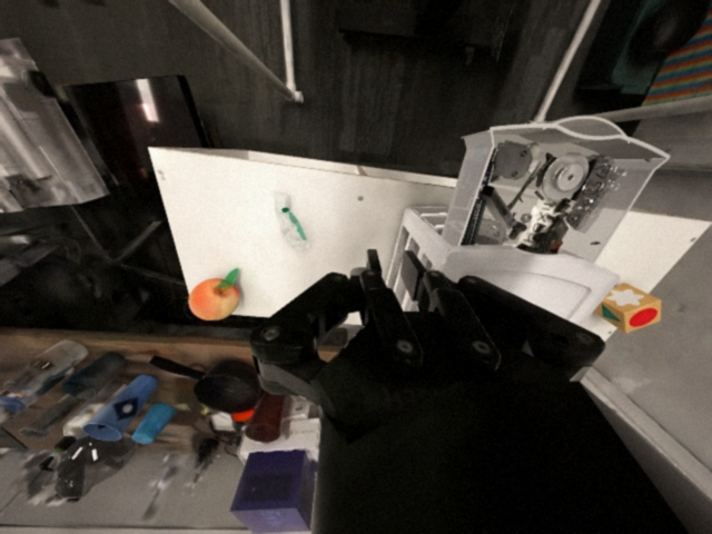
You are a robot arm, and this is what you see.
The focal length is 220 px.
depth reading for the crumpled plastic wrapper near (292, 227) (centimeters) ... 34.1
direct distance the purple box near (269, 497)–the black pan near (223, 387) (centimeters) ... 31.3
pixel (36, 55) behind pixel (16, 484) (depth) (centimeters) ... 11.5
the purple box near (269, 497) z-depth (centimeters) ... 50.1
